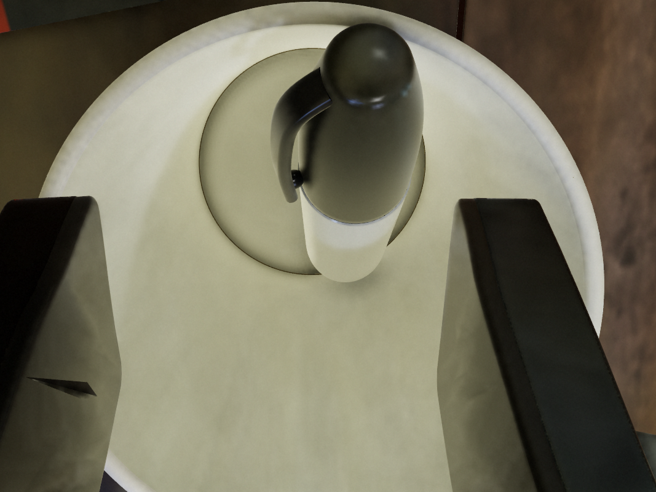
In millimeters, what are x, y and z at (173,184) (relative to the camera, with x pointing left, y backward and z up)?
(36, -212, 14)

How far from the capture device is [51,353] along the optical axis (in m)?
0.060

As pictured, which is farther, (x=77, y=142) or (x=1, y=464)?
(x=77, y=142)

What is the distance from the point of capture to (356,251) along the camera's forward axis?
18.5cm

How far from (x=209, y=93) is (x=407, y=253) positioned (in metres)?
0.065

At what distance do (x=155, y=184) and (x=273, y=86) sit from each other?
5.2 cm

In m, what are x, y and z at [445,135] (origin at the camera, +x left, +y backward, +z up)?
(-0.027, -0.208, 0.025)

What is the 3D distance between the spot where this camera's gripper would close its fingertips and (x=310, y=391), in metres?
0.117

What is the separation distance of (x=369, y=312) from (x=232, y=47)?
0.294 ft

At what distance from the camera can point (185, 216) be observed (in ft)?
0.725

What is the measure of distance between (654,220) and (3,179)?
18.1 centimetres

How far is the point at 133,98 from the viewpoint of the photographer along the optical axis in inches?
5.27

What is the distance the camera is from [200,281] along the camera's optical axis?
0.700 feet

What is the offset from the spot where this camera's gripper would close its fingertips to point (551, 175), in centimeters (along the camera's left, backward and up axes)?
(-3.8, -5.7, 1.5)

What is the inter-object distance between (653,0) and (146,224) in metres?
0.147

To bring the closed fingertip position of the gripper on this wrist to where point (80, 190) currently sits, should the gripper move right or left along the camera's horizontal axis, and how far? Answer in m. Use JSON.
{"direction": "left", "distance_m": 0.034}

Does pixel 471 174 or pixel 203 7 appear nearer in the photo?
pixel 471 174

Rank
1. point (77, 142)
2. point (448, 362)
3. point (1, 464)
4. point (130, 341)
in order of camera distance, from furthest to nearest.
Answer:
point (130, 341), point (77, 142), point (448, 362), point (1, 464)

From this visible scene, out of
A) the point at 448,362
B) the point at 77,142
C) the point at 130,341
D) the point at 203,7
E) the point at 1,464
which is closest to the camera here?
the point at 1,464

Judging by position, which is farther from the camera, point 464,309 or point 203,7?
point 203,7

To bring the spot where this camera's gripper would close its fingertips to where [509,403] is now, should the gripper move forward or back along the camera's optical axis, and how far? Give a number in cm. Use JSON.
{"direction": "back", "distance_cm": 2.7}

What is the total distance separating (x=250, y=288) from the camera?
231 mm

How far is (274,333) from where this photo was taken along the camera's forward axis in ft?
0.709

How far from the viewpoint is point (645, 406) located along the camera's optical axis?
0.920ft

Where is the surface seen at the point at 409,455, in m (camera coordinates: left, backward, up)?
(-0.015, -0.169, -0.039)

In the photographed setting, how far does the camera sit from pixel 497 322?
0.199 ft
